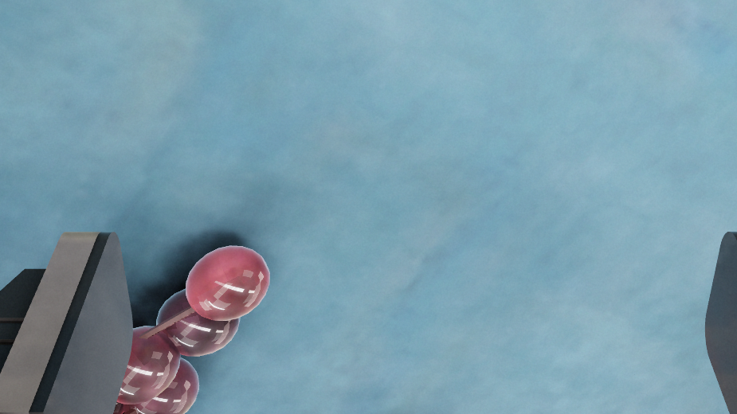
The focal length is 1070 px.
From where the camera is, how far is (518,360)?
35.4cm

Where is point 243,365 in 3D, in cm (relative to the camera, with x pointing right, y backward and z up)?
(-3.8, -32.5, -4.8)

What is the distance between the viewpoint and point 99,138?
0.266 m

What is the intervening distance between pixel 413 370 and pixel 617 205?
8.4cm

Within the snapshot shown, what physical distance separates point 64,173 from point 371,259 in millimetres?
91

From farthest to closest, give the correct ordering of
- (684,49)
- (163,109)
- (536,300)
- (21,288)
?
(536,300), (684,49), (163,109), (21,288)

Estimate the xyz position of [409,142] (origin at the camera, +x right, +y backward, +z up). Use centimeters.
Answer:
(1.1, -28.9, 1.8)

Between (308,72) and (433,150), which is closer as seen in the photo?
(308,72)

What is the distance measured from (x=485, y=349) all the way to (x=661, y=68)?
108mm

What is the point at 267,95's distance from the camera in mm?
270

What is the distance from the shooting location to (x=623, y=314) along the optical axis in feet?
1.156

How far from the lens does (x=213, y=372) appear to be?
32.4 cm

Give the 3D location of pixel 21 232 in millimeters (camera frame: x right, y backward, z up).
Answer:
(-89, -278, -7)

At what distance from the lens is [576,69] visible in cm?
28.7

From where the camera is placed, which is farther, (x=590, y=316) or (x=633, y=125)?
(x=590, y=316)

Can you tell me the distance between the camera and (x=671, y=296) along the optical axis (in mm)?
352

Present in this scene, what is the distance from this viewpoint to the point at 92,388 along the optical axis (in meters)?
0.139

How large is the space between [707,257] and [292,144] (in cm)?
14.8

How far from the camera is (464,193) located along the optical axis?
0.999 feet

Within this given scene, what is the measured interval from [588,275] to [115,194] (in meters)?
0.149

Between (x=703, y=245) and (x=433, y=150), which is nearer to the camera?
(x=433, y=150)

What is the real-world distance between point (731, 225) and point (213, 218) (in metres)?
0.165

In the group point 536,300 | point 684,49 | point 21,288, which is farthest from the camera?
point 536,300
